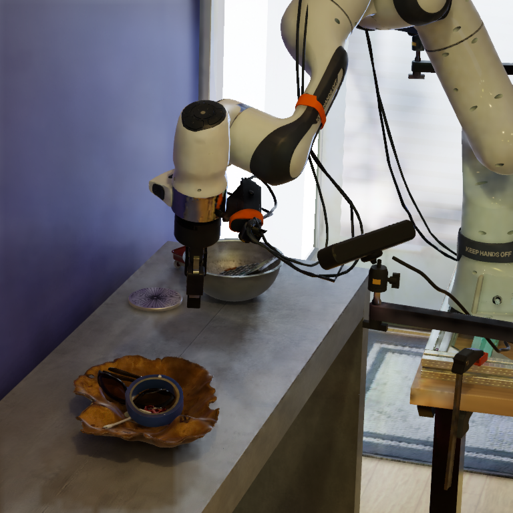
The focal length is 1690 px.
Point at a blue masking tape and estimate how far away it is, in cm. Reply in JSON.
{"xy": [176, 410], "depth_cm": 274.5}
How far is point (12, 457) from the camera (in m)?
2.671
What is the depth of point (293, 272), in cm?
340.7
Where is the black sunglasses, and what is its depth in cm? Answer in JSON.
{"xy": [117, 387], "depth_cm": 279.6}
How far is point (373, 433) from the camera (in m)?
4.370
